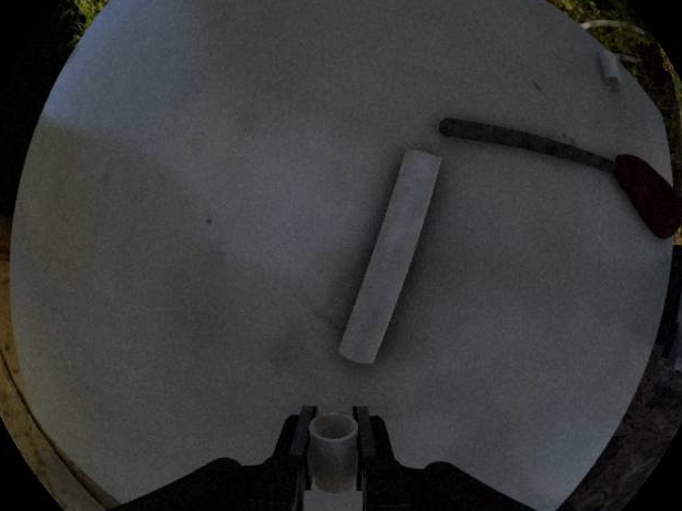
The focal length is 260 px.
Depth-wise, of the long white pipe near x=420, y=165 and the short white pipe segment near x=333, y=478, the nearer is the short white pipe segment.
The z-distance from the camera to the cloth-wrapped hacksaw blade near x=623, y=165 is 11.6 centimetres.
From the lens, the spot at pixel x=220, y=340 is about 14.3 centimetres away.
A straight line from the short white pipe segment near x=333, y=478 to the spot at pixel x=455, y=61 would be 24.4 centimetres long.
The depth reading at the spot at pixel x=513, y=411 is 13.8 centimetres.
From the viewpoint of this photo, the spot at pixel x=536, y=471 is 13.8 centimetres away.
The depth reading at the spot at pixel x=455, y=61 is 13.4 centimetres.
